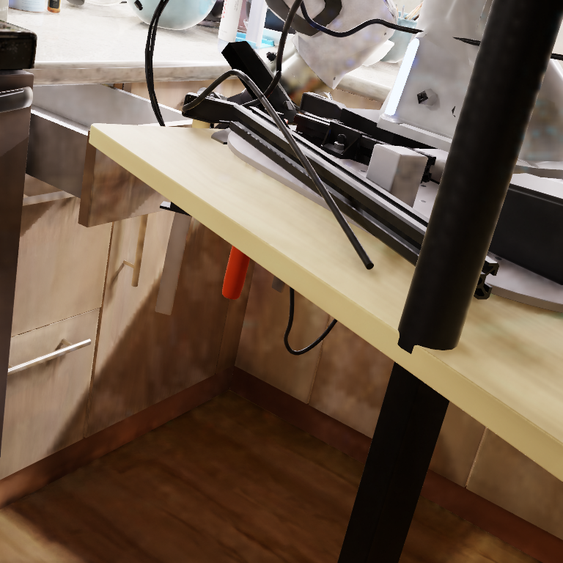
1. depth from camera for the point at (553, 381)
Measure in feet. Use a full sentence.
The camera is separated from the point at (553, 381) by 1.5 ft.
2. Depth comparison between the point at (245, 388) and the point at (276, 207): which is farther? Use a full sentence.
From the camera's viewpoint, the farther of the point at (245, 388) and the point at (276, 207) is the point at (245, 388).
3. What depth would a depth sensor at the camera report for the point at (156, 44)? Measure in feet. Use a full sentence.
The camera is separated from the point at (156, 44) by 5.2 ft.
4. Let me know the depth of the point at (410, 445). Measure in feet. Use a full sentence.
The point at (410, 445) sits 3.7 ft from the camera.
